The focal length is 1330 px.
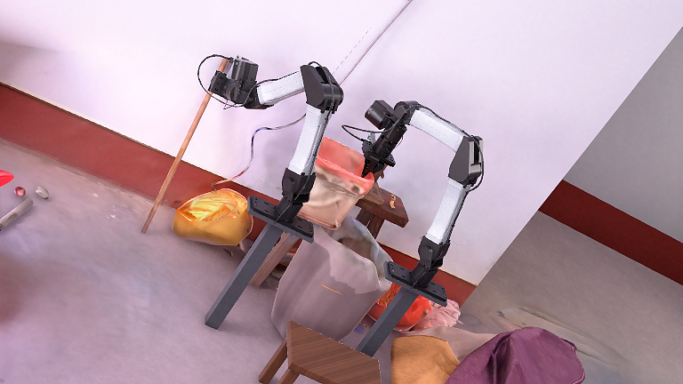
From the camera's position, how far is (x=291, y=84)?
12.216 feet

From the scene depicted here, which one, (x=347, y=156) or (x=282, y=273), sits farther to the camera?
(x=282, y=273)

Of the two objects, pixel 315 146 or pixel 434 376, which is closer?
pixel 315 146

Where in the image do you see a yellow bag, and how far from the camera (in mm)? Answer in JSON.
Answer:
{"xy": [203, 218], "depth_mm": 4195}

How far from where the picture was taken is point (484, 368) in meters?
4.149

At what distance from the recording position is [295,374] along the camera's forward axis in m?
3.658

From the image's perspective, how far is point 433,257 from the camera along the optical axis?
3.844 m

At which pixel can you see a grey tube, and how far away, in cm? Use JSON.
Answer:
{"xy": [12, 214], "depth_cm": 380.1}

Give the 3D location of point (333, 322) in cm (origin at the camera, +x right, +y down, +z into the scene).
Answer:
(-2.6, 39.9, 405.9)

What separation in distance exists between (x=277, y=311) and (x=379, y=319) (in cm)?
34.0

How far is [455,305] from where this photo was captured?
15.549ft

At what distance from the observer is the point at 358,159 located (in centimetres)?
402.8

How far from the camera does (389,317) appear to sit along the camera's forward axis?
155.64 inches

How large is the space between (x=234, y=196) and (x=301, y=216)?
46.4cm

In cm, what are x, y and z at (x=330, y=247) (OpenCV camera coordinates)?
(-3.3, 16.6, 396.7)

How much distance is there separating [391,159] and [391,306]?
437 mm

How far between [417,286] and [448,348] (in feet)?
1.307

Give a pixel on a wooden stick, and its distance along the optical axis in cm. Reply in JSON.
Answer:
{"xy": [208, 97], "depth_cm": 408.6}

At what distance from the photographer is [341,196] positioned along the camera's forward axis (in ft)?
12.764

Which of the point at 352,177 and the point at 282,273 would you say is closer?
the point at 352,177
